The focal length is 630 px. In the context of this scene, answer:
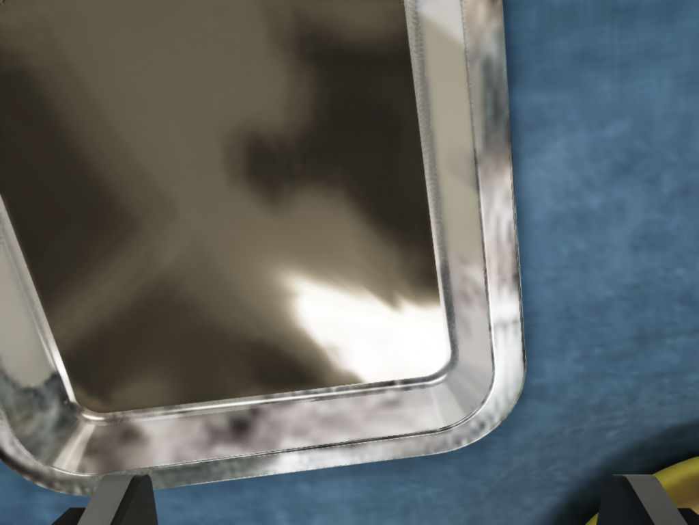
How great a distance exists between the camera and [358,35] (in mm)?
177

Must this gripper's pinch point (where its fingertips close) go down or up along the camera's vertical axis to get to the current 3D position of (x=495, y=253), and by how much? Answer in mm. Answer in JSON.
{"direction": "up", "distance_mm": 46}

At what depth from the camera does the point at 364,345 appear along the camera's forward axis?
21.5 centimetres

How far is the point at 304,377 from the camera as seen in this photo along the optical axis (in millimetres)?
220

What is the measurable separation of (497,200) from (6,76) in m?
0.146

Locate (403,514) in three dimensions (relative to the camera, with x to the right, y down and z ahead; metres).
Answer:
(0.021, 0.098, 0.245)

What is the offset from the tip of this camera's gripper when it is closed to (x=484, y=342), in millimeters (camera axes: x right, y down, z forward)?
(38, -18, 86)

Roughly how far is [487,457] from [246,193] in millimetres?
132

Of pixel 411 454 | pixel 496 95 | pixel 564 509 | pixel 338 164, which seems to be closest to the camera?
pixel 496 95

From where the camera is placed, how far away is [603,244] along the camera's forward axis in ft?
0.661

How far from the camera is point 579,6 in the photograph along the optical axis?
0.175 meters

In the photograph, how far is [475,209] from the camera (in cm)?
18.2

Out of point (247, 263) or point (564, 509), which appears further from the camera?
point (564, 509)

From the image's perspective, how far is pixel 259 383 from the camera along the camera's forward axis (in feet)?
0.725

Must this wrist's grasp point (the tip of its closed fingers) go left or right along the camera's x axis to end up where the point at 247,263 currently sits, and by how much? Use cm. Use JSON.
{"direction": "left", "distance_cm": 3.8}

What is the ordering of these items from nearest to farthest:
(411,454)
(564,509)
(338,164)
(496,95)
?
(496,95), (338,164), (411,454), (564,509)

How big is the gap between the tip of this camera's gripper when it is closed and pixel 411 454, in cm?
10.4

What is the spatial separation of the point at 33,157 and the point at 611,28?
0.174 meters

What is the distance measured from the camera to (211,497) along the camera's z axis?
0.244 meters

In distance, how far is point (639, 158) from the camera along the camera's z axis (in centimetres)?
19.1

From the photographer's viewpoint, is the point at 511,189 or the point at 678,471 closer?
the point at 511,189

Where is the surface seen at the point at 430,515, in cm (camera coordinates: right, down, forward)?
(3.2, 9.9, 24.5)

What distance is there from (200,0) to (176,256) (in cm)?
7.8

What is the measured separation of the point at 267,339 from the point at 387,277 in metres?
0.046

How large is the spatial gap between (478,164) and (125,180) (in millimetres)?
106

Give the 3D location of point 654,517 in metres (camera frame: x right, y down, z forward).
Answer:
(0.047, 0.039, 0.096)

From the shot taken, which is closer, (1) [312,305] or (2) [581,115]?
(2) [581,115]
